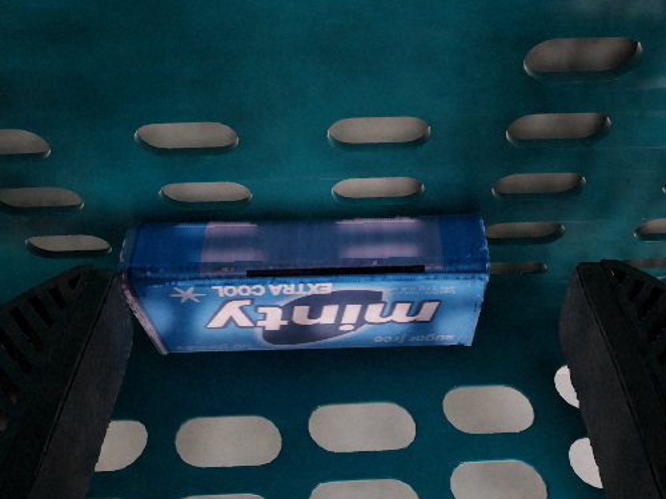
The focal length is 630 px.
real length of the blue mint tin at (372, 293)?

About 0.077 metres.

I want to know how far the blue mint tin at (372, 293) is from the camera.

About 0.136 metres.

